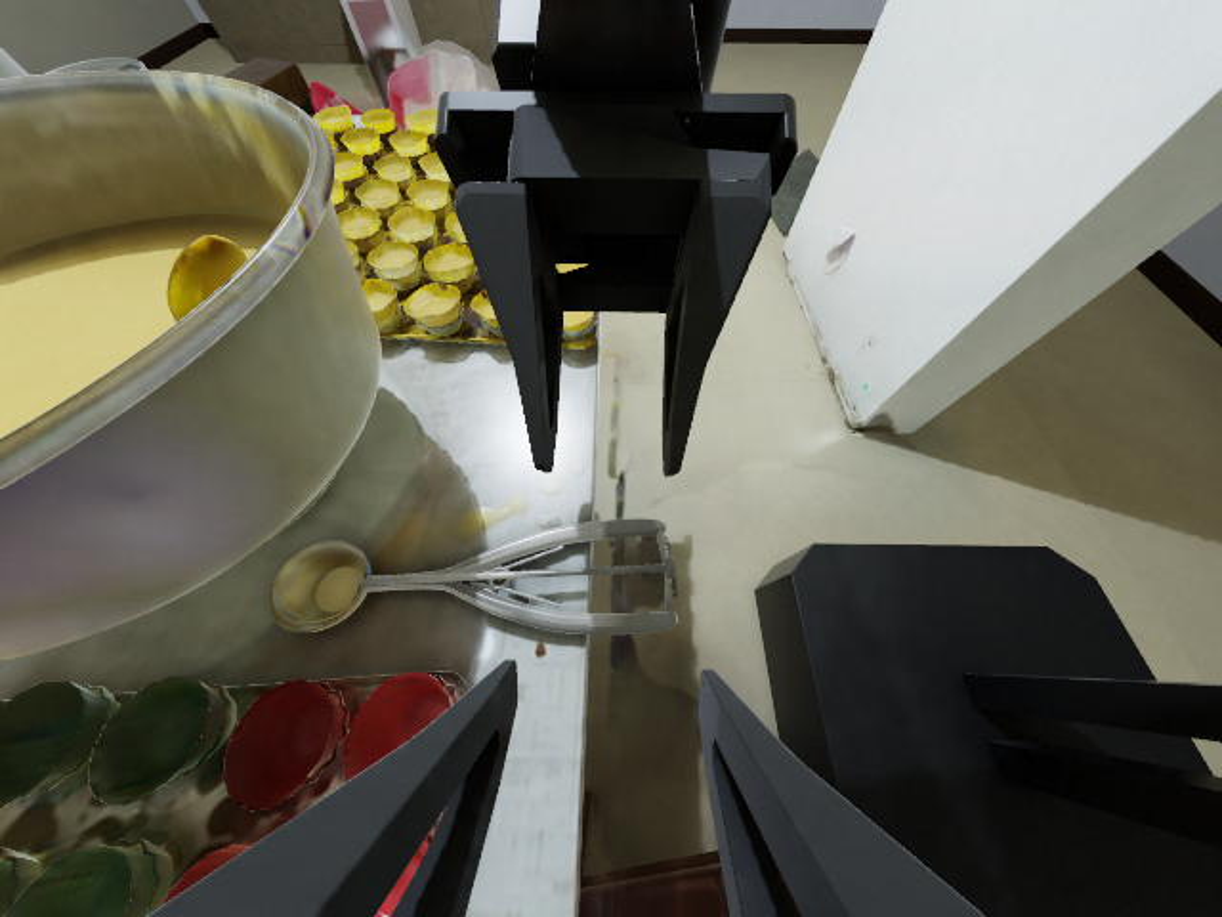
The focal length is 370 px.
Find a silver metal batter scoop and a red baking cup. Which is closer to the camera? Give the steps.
Silver metal batter scoop: pixel (329, 570), depth ≈ 20.4 cm
Red baking cup: pixel (289, 711), depth ≈ 16.6 cm
Comparison: 16.6 < 20.4
Closer: red baking cup
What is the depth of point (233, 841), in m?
0.151
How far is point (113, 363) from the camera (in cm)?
16.8
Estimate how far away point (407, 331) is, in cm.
29.5
